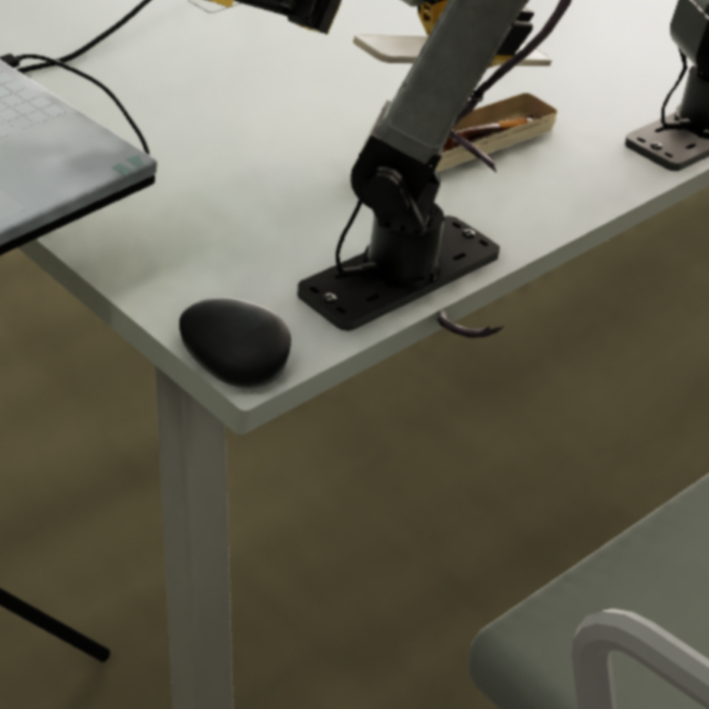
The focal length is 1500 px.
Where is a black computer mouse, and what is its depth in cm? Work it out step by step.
Pixel: (238, 348)
Edge pixels: (179, 323), (286, 359)
Size in pixels = sqrt((286 - 179)^2 + (359 - 323)^2) = 113 px
Physical size: about 9.8 cm
Depth = focal length * physical size / size in pixels = 1500 * 9.8 / 113 = 130.1 cm
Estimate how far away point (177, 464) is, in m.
1.36
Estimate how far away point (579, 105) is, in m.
1.66
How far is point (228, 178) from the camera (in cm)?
148.6
